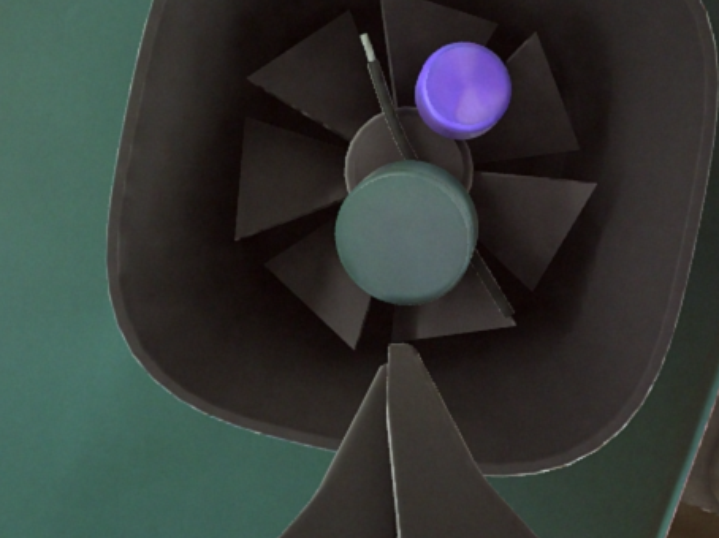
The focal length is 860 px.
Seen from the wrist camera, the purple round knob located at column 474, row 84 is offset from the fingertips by 2.1 centimeters to the right.
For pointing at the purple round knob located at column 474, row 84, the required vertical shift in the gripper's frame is down.
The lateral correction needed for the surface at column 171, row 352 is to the left.
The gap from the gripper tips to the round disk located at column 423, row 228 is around 12.0 centimeters.
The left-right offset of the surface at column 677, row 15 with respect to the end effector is 7.1 centimeters to the right.
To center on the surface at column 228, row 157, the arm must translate left.
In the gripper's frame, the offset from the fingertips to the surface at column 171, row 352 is 6.0 centimeters to the left, 7.3 centimeters down and 8.8 centimeters forward.
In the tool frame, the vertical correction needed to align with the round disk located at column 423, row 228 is 4.8 centimeters down.
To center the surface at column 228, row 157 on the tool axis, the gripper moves 5.7 centimeters to the left and 5.8 centimeters down.
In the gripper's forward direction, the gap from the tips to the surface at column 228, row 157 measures 16.8 centimeters.
